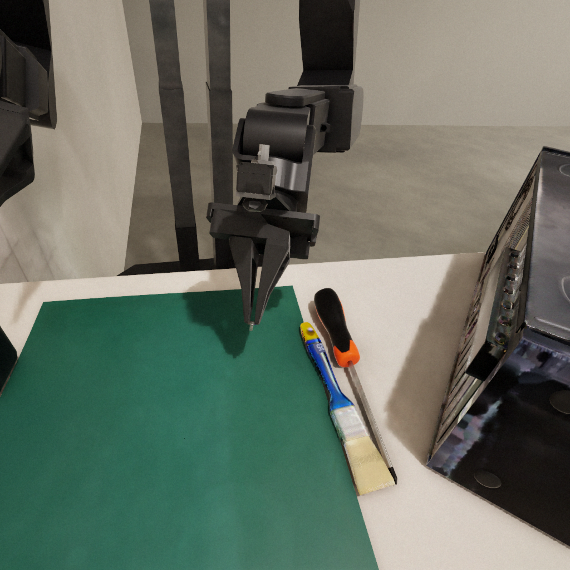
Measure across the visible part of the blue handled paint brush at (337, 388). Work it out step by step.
Real span: about 17.7 cm
Edge pixels: (312, 325), (377, 489)
Span in pixels = sqrt((377 - 312)^2 + (489 - 325)^2) = 176 px
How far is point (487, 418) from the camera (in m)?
0.254
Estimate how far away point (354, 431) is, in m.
0.327
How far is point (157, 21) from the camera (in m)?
0.621
